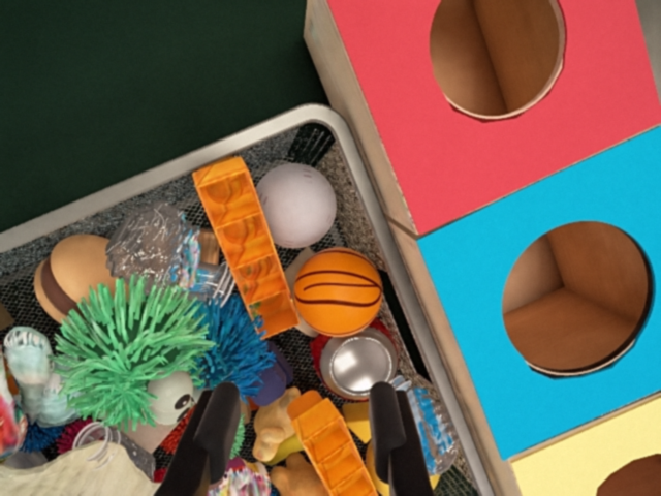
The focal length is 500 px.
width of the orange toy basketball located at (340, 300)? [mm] 58 mm
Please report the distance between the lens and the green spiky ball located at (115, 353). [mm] Looks like 276 mm.
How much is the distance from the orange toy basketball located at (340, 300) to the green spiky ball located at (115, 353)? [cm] Looks like 13.2 cm.
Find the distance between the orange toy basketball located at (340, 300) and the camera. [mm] Looks like 309 mm.
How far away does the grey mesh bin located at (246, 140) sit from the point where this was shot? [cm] It's about 29.5 cm away.
